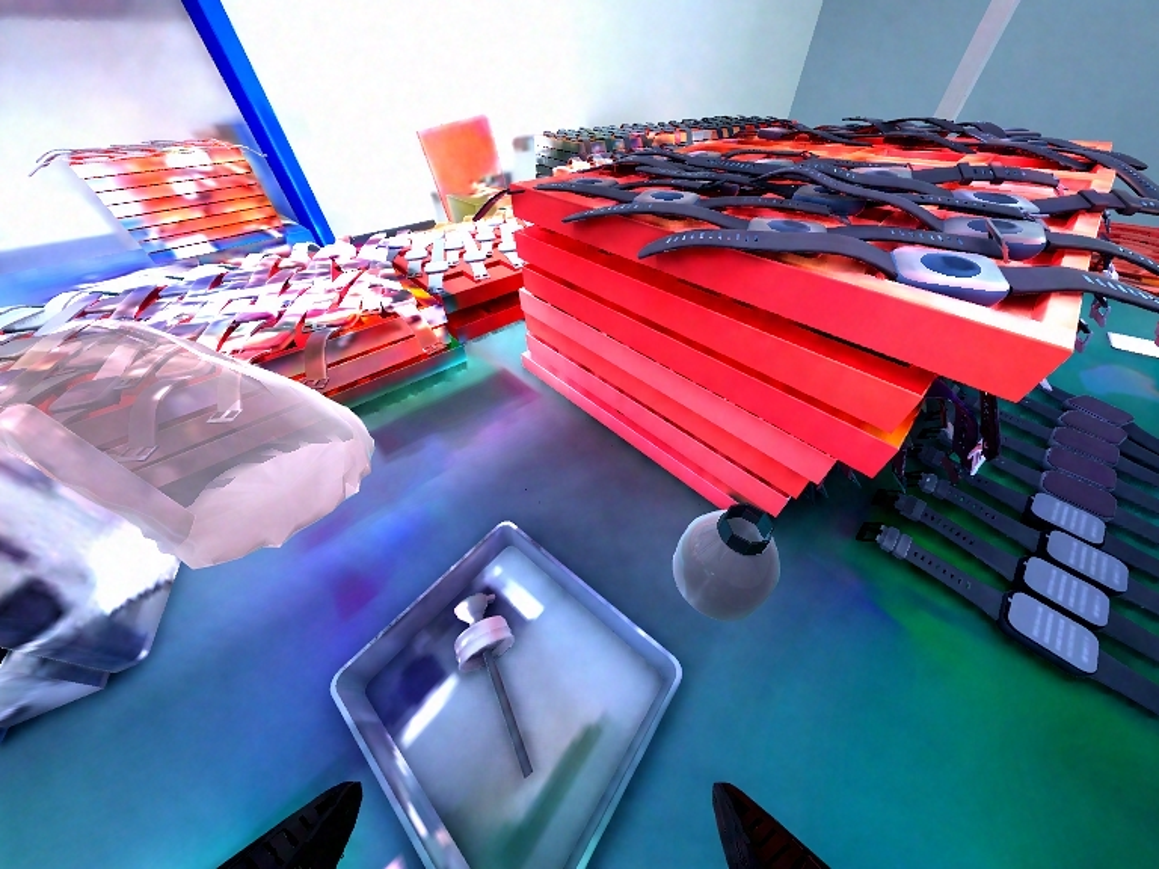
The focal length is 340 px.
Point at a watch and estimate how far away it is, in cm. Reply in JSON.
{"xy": [1070, 604], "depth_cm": 23.4}
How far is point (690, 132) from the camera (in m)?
1.17
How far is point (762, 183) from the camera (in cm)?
24.9
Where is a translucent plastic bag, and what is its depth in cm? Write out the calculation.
Location: (153, 427)
Edges: (138, 526), (209, 348)
Apparent size = sqrt((209 - 138)**2 + (526 - 348)**2) = 192 px
Physical size ~ 13.5 cm
Depth = focal length * physical size / apparent size = 340 * 13.5 / 192 = 23.9 cm
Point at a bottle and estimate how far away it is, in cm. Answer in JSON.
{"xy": [722, 560], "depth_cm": 21.3}
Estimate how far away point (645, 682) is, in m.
0.22
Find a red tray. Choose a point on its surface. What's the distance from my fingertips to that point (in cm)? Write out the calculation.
Where the fingertips would meet: pixel (544, 721), depth ~ 11.0 cm
Red tray: pixel (735, 477), depth ~ 28.5 cm
Ahead = object depth - fingertip depth = 28.5 - 11.0 = 17.5 cm
Right of the fingertips ~ 14.1 cm
Down from the fingertips ~ -5.7 cm
Straight-line distance = sqrt(ahead**2 + right**2 + down**2) = sqrt(17.5**2 + 14.1**2 + (-5.7)**2) = 23.2 cm
